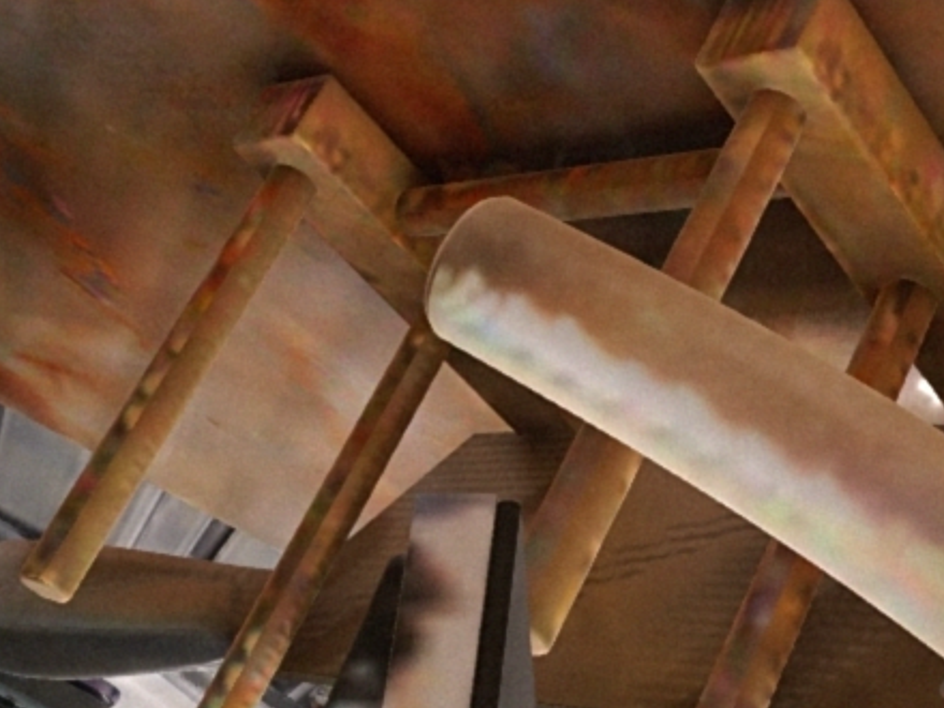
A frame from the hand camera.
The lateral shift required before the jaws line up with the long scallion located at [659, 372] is 8 mm to the left.
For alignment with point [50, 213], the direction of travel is left.
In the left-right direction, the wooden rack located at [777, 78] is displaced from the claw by 8 mm to the right.
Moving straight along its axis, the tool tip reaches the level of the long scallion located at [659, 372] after 55 mm.
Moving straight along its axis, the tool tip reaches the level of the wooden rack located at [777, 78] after 145 mm.
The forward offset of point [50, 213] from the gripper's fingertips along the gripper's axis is 274 mm.
